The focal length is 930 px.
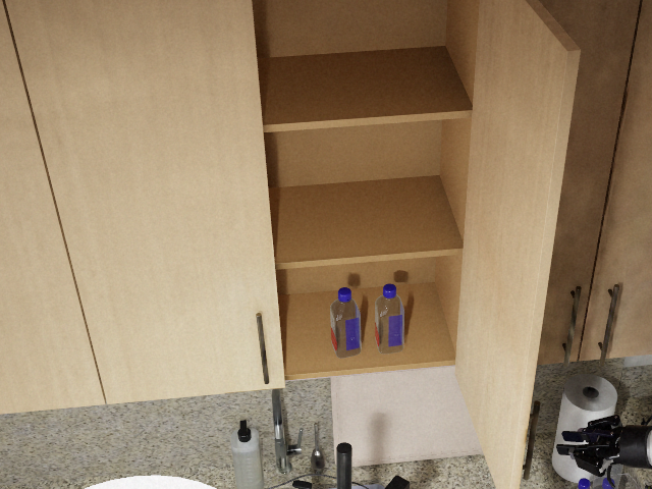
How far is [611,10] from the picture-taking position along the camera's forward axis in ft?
5.38

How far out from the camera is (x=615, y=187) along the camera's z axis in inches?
73.73

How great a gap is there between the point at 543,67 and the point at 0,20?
894 millimetres

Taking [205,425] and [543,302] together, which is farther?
[205,425]

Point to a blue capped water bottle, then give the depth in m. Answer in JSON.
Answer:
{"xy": [348, 330], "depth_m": 2.117}

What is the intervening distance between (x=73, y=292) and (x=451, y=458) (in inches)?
50.87

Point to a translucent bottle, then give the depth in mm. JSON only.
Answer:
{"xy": [242, 468], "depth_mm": 2557}

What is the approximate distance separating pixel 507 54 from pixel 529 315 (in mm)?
427

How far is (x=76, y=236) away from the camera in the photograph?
182.8 centimetres

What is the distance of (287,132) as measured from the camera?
2.09 m

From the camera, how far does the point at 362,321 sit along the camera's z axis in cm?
227.4

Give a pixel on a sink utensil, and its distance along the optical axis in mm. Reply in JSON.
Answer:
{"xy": [316, 460], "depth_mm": 2624}

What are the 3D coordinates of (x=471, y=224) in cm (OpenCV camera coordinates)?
(28.9, -3.9, 183.7)

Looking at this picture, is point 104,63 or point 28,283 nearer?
point 104,63

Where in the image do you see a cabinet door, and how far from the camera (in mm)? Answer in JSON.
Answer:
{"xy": [508, 175], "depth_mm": 1550}

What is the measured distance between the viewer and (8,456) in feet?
8.57

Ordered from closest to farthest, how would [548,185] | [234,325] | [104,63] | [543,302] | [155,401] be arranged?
[548,185] < [543,302] < [104,63] < [234,325] < [155,401]

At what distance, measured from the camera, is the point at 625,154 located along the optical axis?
5.990ft

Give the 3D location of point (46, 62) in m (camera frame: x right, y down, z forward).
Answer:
(-0.482, -0.314, 1.607)

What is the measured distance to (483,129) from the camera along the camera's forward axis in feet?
5.49

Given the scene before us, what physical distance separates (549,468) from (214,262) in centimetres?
130.3
